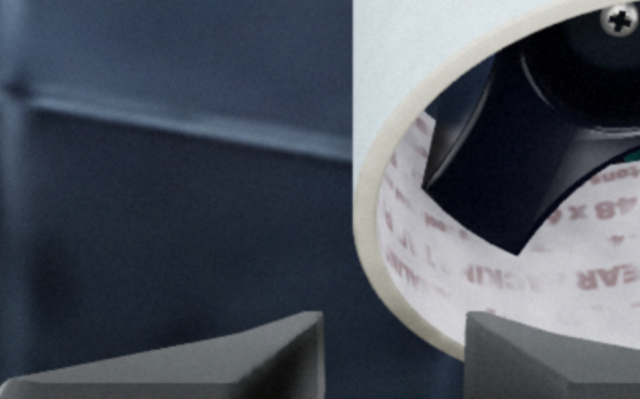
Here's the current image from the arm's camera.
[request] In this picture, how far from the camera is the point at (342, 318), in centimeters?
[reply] 29.8 cm
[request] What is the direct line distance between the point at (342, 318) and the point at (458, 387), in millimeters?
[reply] 32 mm
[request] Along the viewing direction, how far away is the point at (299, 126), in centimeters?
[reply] 27.7 cm
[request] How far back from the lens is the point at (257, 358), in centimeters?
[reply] 11.6 cm
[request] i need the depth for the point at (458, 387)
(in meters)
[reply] 0.301 m
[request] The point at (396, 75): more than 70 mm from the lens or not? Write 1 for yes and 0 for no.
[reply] 1
